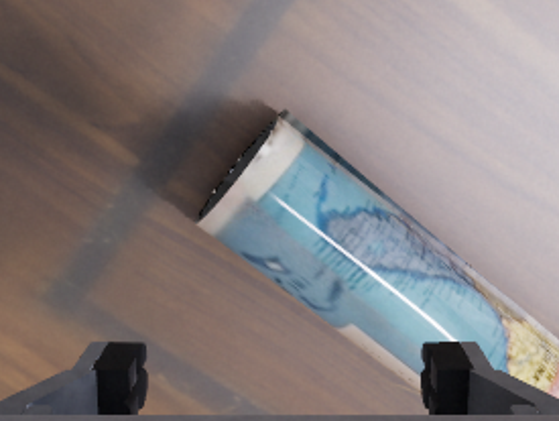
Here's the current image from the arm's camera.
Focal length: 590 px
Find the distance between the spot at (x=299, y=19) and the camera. The camera sees the spot at (x=299, y=19) at a depth of 11.6 inches.
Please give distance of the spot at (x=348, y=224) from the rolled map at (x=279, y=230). The spot at (x=348, y=224) and the rolled map at (x=279, y=230) are 1.3 inches apart.
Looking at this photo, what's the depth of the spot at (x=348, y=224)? The spot at (x=348, y=224) lies at roughly 10.7 inches from the camera.
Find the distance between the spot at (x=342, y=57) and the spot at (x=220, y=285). Measured point to point, the spot at (x=342, y=57) and the spot at (x=220, y=285) are 5.6 inches apart.
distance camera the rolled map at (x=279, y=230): Relative to the camera, the rolled map at (x=279, y=230) sits at a depth of 10.5 inches.
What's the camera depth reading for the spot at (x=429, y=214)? The distance between the lens and the spot at (x=429, y=214) is 12.9 inches.
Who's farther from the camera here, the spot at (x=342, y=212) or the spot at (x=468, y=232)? Looking at the spot at (x=342, y=212) and the spot at (x=468, y=232), the one further back is the spot at (x=468, y=232).
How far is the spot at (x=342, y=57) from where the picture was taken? The camera depth at the spot at (x=342, y=57) is 11.9 inches.
